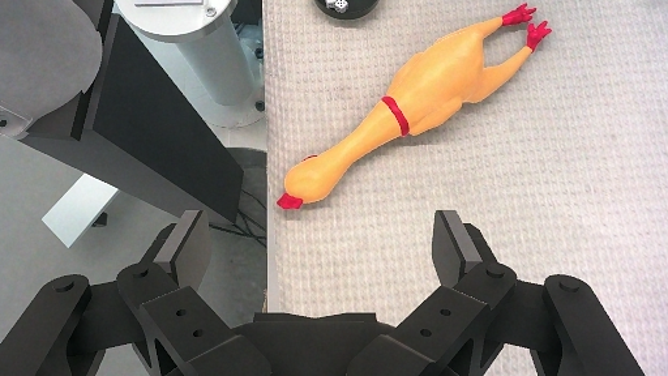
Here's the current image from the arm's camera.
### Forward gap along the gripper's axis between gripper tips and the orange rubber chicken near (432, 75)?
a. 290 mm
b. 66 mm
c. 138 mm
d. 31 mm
a.

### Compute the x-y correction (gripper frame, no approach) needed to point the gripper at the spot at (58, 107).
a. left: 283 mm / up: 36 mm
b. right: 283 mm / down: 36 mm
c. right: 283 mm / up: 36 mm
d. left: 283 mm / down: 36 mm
d.

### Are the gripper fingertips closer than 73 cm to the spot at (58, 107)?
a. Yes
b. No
a.

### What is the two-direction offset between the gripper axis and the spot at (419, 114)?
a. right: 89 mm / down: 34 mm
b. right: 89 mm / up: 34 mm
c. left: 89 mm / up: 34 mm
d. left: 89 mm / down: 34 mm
a.

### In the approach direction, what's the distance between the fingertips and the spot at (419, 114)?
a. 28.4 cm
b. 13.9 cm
a.

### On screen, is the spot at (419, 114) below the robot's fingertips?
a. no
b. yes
a.

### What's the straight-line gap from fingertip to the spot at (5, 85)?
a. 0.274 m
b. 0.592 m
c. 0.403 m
c.

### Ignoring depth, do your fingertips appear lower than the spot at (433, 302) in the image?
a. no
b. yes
a.

